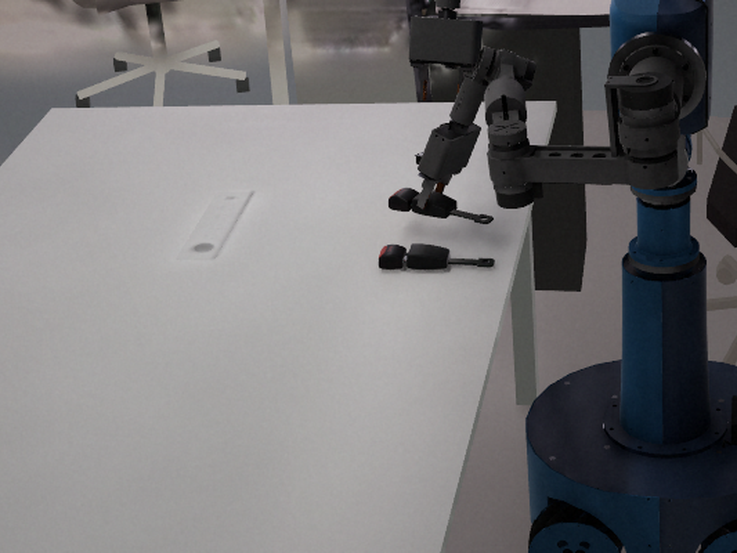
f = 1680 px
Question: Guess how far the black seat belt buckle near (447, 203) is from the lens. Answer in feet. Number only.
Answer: 10.5

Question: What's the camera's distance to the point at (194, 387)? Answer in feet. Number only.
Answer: 9.3

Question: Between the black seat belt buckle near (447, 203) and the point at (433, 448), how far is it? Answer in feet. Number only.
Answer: 2.3

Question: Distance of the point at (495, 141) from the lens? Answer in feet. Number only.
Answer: 9.2

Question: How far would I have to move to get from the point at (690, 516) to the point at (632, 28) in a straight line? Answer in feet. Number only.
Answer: 3.2

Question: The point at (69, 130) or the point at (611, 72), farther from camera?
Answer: point at (69, 130)

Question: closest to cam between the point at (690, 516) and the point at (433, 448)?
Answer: point at (433, 448)

